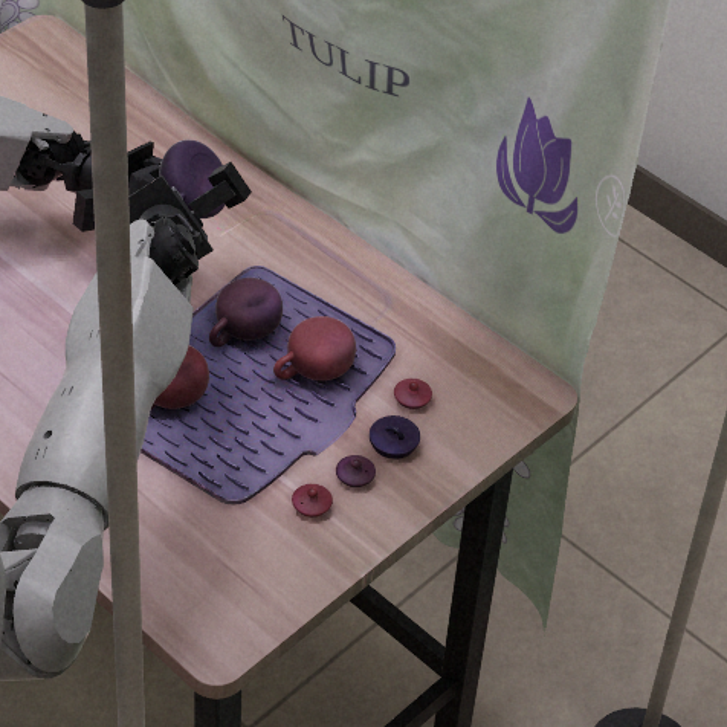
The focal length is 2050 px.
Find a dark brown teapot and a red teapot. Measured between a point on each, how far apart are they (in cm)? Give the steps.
Dark brown teapot: at (245, 297), depth ≈ 245.2 cm
Red teapot: at (310, 344), depth ≈ 240.1 cm
Gap in the image plane ≈ 9.6 cm
Depth gap = 245.2 − 240.1 = 5.1 cm
Distance = √(gap in the image plane² + depth gap²) = √(9.6² + 5.1²) = 10.9 cm
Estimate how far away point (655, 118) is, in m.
3.67
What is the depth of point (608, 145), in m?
2.24
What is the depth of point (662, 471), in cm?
335.0
